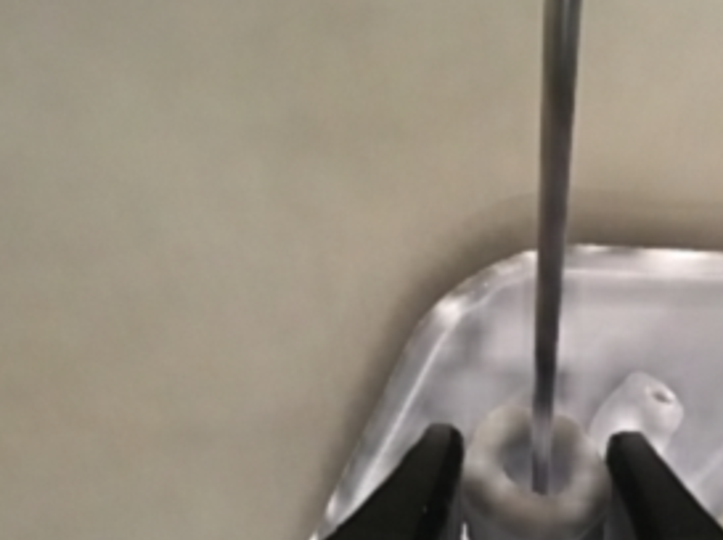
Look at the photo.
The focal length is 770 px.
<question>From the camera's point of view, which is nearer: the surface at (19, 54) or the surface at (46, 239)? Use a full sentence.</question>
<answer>Checking the surface at (19, 54) against the surface at (46, 239), the one with less depth is the surface at (19, 54).</answer>
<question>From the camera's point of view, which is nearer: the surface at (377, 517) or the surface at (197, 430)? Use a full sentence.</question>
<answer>Checking the surface at (377, 517) against the surface at (197, 430), the one with less depth is the surface at (377, 517).</answer>
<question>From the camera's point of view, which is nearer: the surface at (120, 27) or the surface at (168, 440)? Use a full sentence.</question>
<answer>Checking the surface at (120, 27) against the surface at (168, 440), the one with less depth is the surface at (120, 27).</answer>
